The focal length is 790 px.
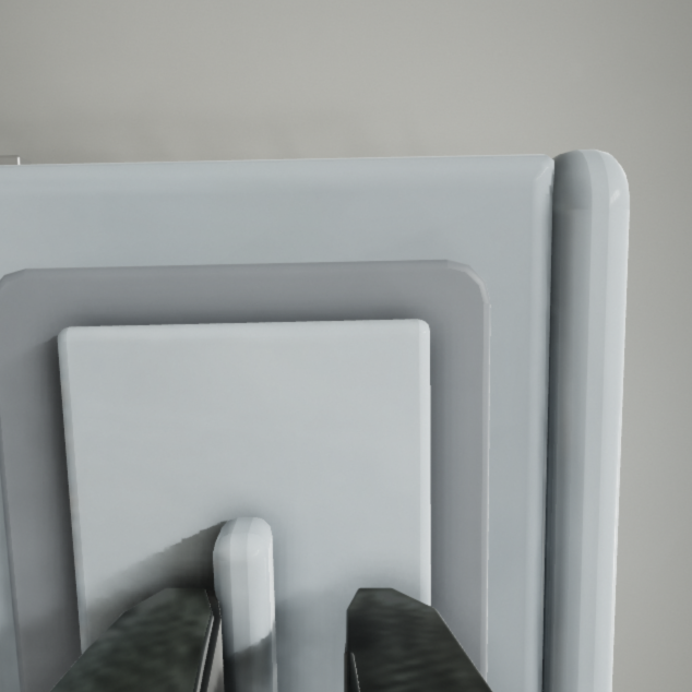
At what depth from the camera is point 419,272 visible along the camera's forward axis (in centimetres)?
10.8

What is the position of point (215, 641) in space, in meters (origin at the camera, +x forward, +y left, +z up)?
(0.087, 0.015, -0.034)

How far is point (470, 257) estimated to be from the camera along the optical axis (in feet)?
0.364

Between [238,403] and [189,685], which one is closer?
[189,685]

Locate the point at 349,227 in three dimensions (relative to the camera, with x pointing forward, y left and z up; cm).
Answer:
(11.0, -0.1, 1.6)

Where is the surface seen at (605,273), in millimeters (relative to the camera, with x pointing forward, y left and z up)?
(109, -35, 10)

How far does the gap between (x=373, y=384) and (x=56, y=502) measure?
0.156ft

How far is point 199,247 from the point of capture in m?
0.110

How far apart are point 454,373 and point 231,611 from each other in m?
0.043

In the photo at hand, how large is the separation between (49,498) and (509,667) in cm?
7.2

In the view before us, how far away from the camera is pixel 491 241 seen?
111mm

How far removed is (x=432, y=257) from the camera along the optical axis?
111 mm

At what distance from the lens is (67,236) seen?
10.9 centimetres

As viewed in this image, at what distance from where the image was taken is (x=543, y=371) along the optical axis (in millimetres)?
113

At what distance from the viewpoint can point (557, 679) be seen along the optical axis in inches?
4.47

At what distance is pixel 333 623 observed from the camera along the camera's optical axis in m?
0.106

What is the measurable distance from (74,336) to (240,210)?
0.028m

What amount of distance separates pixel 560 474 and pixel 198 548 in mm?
52

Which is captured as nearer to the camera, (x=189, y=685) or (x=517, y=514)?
(x=189, y=685)

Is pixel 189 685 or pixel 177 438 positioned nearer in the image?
pixel 189 685

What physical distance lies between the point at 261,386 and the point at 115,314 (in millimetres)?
22
